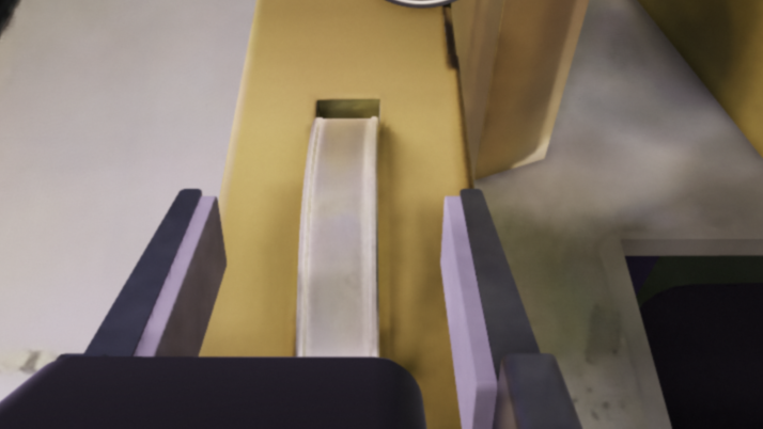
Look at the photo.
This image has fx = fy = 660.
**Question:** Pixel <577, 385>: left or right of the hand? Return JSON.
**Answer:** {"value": "right"}

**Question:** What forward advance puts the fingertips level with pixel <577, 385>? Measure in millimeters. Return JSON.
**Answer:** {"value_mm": 211}

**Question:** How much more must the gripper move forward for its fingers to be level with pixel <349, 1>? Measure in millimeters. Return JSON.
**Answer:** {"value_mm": 126}

